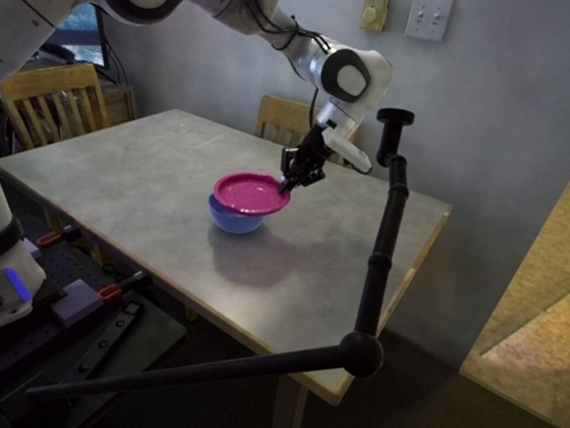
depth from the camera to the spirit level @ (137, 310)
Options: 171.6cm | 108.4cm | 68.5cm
68.5cm
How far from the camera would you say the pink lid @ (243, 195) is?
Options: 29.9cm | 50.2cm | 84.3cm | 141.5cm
84.3cm
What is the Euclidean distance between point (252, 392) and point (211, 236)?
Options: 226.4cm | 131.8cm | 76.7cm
76.7cm
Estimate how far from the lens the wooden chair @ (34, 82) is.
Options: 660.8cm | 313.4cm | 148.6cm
148.6cm
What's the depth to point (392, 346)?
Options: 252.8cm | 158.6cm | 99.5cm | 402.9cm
158.6cm
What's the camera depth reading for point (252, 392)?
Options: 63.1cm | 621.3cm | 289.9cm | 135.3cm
135.3cm
